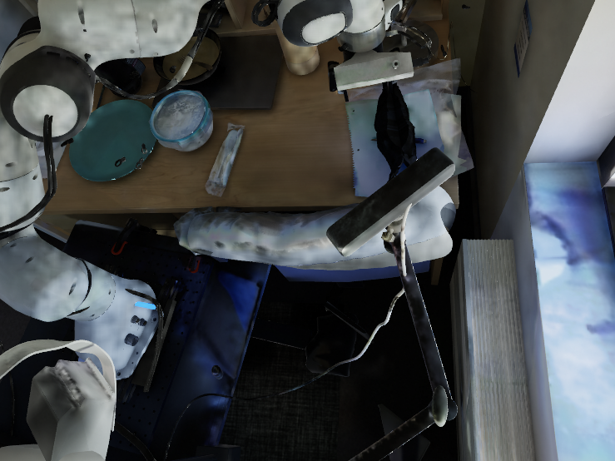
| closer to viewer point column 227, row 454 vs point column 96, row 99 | point column 227, row 454 |
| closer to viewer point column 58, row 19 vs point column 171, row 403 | point column 58, row 19 |
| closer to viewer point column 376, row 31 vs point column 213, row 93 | point column 376, row 31 |
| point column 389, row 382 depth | 1659 millimeters |
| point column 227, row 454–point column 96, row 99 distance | 1068 millimeters |
